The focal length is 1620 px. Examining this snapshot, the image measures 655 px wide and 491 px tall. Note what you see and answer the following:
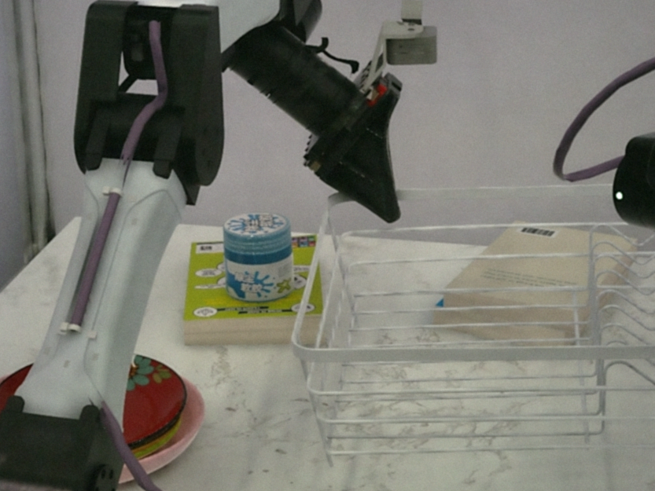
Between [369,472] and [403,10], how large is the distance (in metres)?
0.395

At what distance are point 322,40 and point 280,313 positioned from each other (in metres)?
0.255

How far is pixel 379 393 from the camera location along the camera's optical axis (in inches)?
45.87

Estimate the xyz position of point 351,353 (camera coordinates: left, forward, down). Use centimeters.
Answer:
(-1.7, 115.0, 7.6)

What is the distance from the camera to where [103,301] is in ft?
3.494

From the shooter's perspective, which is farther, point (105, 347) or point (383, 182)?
point (383, 182)

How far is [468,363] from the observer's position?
1471 mm

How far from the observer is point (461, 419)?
1176 millimetres

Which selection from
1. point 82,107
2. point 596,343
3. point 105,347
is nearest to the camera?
point 105,347

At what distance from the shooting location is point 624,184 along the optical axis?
1.078m

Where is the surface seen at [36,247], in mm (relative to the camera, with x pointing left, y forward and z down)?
(325, 1813, 2)

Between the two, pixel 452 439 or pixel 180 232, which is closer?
pixel 452 439

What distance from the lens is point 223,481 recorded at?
4.178 ft

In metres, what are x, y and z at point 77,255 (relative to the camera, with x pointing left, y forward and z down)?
(0.167, 1.086, 0.007)

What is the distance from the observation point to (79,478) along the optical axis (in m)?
0.999

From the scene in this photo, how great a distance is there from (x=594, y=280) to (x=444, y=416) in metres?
0.174

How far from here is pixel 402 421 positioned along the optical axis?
118.1cm

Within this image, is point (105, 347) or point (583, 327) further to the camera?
point (583, 327)

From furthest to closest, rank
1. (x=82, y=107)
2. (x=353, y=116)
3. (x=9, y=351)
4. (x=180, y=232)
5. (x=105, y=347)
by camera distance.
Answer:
1. (x=180, y=232)
2. (x=9, y=351)
3. (x=353, y=116)
4. (x=82, y=107)
5. (x=105, y=347)

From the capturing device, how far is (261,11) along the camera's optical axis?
4.212 ft

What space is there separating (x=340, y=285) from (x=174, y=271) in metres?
0.175

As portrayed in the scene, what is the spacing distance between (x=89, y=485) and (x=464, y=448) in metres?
0.310

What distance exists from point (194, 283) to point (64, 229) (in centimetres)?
27.3
